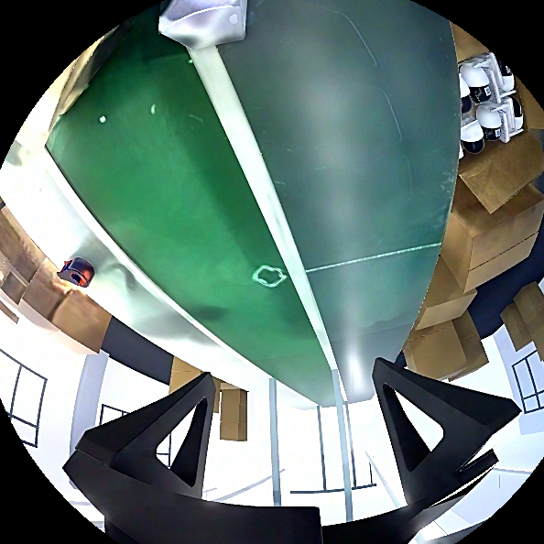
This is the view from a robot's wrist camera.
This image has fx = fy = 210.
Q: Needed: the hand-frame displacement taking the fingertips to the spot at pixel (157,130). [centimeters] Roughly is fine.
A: left by 22 cm, up by 25 cm, forward by 25 cm
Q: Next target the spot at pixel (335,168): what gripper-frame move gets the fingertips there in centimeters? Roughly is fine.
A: right by 9 cm, up by 17 cm, forward by 31 cm
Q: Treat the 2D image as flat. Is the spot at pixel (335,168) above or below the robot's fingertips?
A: above
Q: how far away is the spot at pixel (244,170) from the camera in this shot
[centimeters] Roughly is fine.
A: 34 cm
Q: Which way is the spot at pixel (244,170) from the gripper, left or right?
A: left
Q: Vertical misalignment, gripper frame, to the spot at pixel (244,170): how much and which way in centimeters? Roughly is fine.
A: up by 16 cm
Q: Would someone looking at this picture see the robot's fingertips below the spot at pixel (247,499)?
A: no
